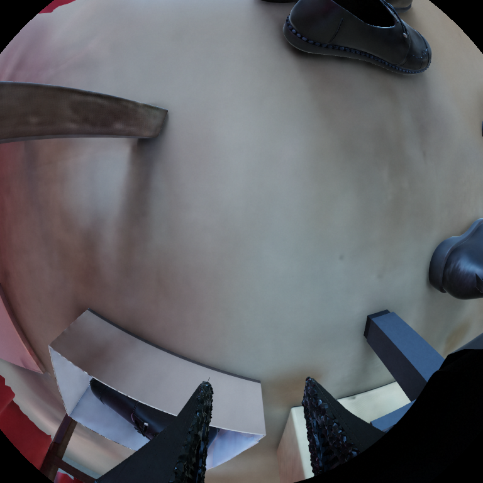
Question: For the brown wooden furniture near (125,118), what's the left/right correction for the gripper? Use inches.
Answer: left: 4.4 inches

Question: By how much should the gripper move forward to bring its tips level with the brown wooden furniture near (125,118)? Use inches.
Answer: about 4.0 inches

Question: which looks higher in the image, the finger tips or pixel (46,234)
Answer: pixel (46,234)

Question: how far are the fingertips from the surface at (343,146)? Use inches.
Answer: about 9.5 inches

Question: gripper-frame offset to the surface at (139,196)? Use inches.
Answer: left: 4.9 inches, up: 3.5 inches, forward: 6.1 inches

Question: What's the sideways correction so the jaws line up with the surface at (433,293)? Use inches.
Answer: right: 12.9 inches

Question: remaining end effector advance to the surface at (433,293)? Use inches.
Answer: about 6.0 inches

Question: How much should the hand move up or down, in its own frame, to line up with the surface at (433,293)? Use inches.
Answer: down: 2.3 inches

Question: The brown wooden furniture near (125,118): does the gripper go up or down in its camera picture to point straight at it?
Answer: up

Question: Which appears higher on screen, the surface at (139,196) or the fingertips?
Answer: the surface at (139,196)

